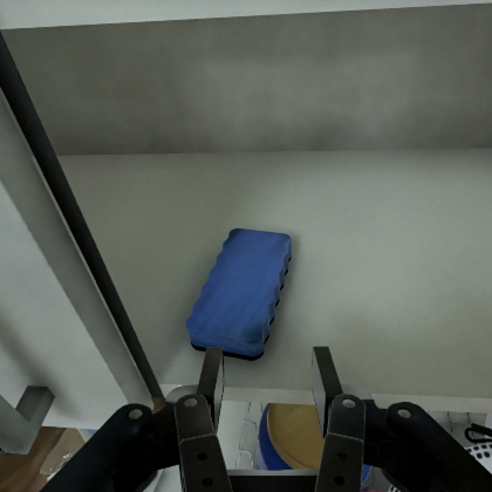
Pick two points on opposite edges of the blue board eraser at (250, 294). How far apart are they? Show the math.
Physical span ≈ 5.4 cm
Edges: (207, 282), (278, 302)
Span in pixels = √((278 − 207)² + (302 − 282)²) = 74 px
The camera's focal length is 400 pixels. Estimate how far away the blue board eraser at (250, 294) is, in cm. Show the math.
Depth = focal length × physical span ÷ span in pixels = 400 × 5.4 ÷ 74 = 29.2 cm
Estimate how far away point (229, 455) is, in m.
0.700
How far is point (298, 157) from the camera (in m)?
0.456
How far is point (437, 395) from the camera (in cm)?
24.0
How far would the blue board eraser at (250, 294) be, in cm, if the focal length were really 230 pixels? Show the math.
Depth = focal length × physical span ÷ span in pixels = 230 × 5.4 ÷ 74 = 16.8 cm
